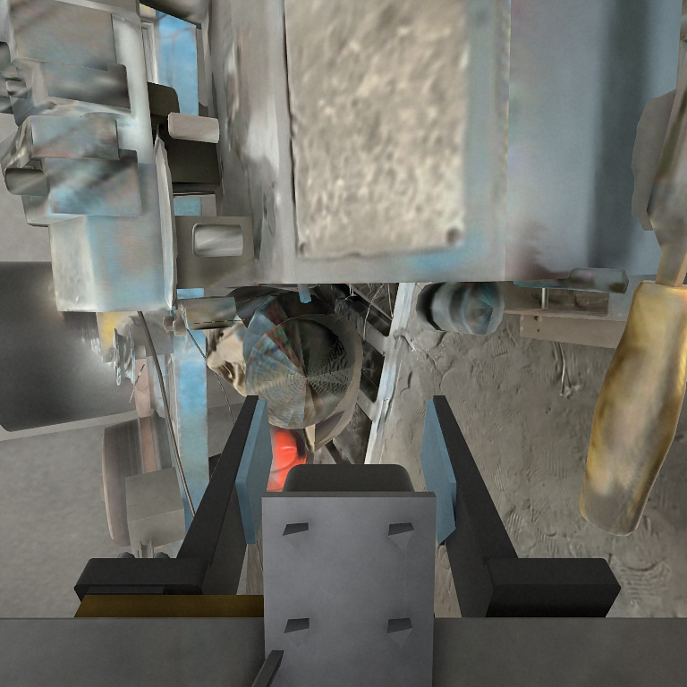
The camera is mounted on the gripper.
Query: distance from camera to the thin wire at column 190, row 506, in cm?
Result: 51.7 centimeters.
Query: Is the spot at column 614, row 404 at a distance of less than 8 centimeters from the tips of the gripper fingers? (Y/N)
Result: N.
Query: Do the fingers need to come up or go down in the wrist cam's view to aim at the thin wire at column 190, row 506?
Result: Down.
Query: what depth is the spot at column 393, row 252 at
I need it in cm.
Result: 20.2 centimeters.
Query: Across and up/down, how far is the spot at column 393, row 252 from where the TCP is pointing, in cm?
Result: 2.2 centimeters right, 4.4 centimeters up.
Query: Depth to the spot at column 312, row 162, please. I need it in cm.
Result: 22.4 centimeters.
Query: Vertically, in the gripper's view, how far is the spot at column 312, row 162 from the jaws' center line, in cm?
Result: 7.7 centimeters up.
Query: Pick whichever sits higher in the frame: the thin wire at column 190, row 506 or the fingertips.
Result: The fingertips.
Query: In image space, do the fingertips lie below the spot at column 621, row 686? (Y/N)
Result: N.
